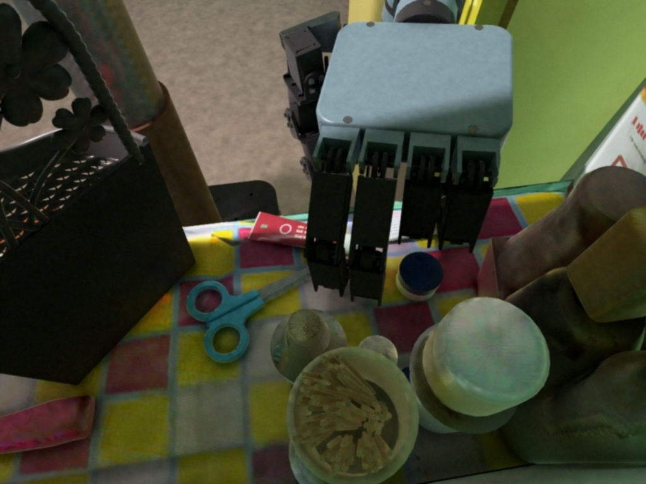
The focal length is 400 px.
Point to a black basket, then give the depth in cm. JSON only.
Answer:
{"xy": [124, 246], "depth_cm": 24.5}

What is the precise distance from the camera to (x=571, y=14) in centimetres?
46.0

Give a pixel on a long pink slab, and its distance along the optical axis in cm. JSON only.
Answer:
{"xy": [50, 415], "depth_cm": 25.2}

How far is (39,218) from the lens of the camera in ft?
0.615

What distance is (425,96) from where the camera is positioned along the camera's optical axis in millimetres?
224

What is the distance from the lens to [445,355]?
147 mm

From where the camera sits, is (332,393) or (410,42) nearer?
(332,393)

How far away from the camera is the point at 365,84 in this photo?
9.18 inches

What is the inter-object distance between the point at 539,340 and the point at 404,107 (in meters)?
0.138

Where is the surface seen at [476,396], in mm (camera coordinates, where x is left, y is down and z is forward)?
(-54, 55, 141)

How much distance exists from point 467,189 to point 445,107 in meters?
0.047

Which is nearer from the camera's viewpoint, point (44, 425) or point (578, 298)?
point (578, 298)

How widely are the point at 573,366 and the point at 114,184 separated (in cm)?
24.4

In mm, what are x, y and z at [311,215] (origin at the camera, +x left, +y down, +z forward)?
(6, -15, 227)

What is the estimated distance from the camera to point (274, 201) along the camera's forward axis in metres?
1.332

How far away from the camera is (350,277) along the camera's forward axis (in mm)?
245

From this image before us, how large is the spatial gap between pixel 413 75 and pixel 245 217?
1111 millimetres

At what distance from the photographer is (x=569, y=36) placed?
48.6 cm

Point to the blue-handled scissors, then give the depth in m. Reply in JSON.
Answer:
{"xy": [238, 305], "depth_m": 0.299}

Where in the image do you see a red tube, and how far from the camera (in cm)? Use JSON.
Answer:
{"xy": [287, 230], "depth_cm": 32.8}

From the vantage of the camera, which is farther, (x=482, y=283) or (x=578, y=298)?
(x=482, y=283)
